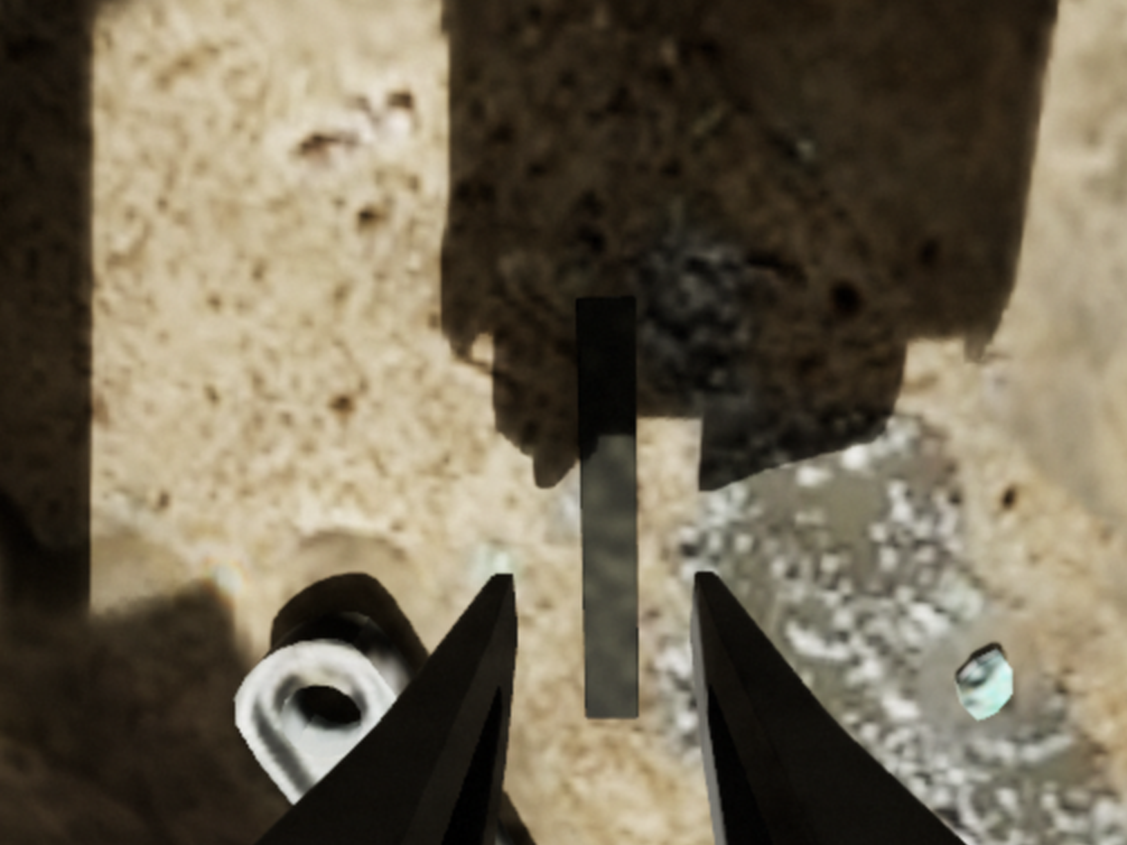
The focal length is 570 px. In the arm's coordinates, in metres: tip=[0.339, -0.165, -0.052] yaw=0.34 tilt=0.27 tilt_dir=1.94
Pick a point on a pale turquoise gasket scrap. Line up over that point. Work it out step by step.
Pale turquoise gasket scrap: pixel (980, 675)
Where the gripper would land: (604, 545)
Error right in the picture ≈ 0.073 m
Error up in the picture ≈ -0.027 m
Picture right, in the arm's axes = (cos(yaw), sin(yaw)) = (cos(0.34), sin(0.34)) = (0.943, 0.333)
Picture up, in the arm's axes = (-sin(yaw), cos(yaw)) = (-0.333, 0.943)
Move = error right * picture right + error up * picture up = 0.073 * (0.943, 0.333) + (-0.027) * (-0.333, 0.943) = (0.078, -0.001) m
Target = tip + move = (0.339, -0.165) + (0.078, -0.001) = (0.417, -0.166) m
Length of the move = sqrt(0.078^2 + (-0.001)^2) = 0.078 m
Lined up already (within 0.02 m)? 0.078 >= 0.02, so no
